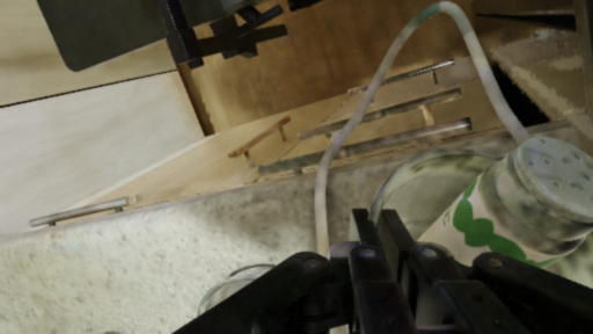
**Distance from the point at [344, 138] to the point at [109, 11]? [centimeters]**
26.9 cm.

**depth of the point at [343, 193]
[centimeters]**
25.0 cm.

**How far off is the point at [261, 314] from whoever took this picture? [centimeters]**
9.6 cm.

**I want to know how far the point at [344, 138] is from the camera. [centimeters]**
27.8 cm.

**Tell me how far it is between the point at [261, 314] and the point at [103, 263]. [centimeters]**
32.1 cm.

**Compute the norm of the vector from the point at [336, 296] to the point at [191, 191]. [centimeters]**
43.9 cm.

